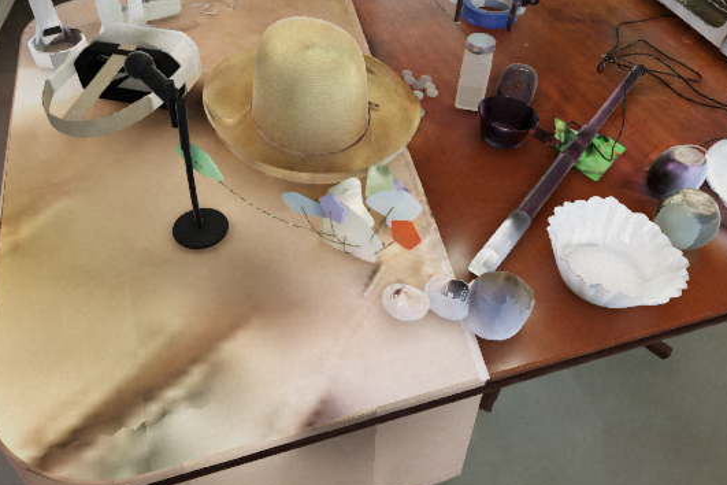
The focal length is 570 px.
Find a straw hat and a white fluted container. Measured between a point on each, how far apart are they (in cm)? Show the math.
Straw hat: at (296, 123), depth ≈ 75.6 cm
White fluted container: at (625, 254), depth ≈ 69.1 cm
Offset across the image ≈ 44.2 cm
Depth offset = 75.6 - 69.1 = 6.5 cm
Distance = √(offset across the image² + depth offset²) = √(44.2² + 6.5²) = 44.7 cm
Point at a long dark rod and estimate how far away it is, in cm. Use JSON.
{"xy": [542, 192], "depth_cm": 73.4}
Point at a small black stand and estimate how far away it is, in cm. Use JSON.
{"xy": [199, 232], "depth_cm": 69.8}
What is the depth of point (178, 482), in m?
0.524
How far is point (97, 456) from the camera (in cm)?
51.8
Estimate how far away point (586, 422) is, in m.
1.389
